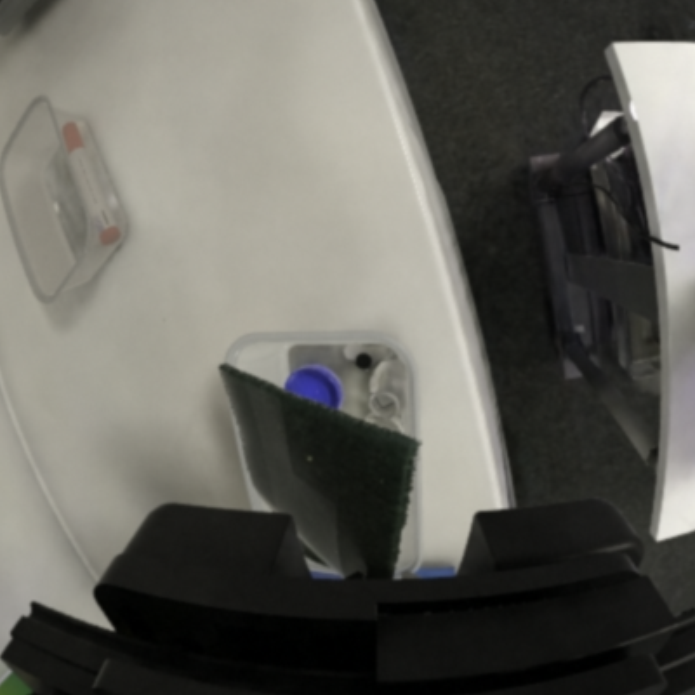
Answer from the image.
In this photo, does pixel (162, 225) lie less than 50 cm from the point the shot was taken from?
Yes
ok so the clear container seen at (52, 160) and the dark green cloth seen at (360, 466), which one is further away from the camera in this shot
The clear container
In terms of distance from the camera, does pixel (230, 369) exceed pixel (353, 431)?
Yes
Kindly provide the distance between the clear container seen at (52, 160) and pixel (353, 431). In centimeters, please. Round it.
About 41 cm
